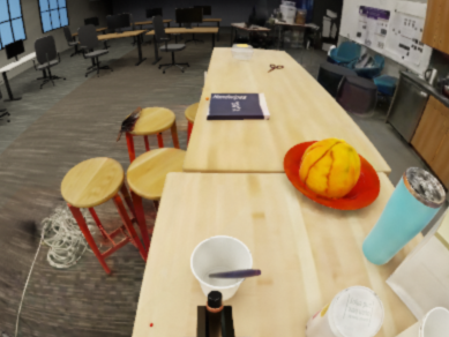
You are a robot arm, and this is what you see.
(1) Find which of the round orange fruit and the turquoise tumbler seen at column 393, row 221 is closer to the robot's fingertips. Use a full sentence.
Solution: Between the round orange fruit and the turquoise tumbler seen at column 393, row 221, the closer to the fingers is the turquoise tumbler.
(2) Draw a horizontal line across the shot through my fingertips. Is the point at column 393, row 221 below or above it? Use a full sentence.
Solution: The point at column 393, row 221 appears above the fingertips in the shot.
